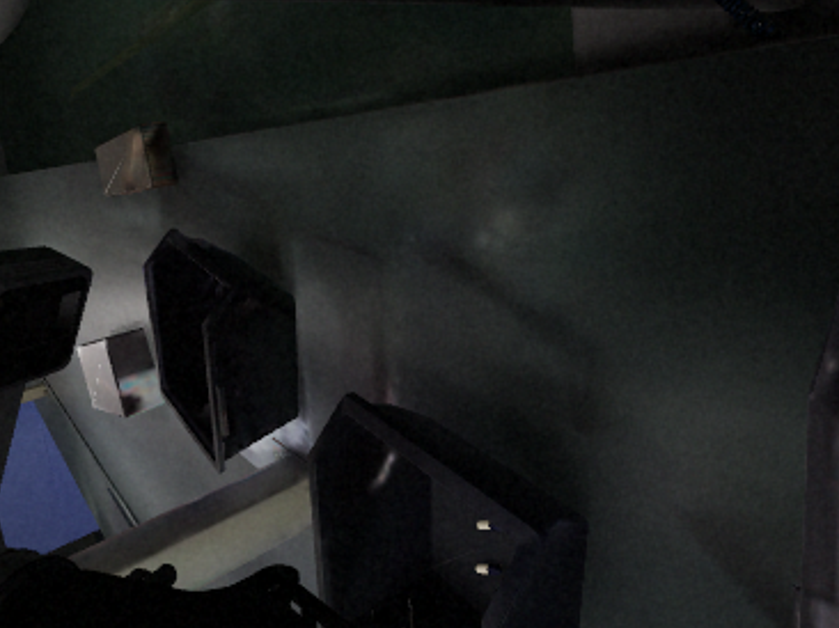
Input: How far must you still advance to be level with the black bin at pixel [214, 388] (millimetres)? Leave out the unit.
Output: 235
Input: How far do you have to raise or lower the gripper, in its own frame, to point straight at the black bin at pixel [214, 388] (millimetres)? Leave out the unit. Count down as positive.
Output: 18
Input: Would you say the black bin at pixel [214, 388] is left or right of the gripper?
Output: left
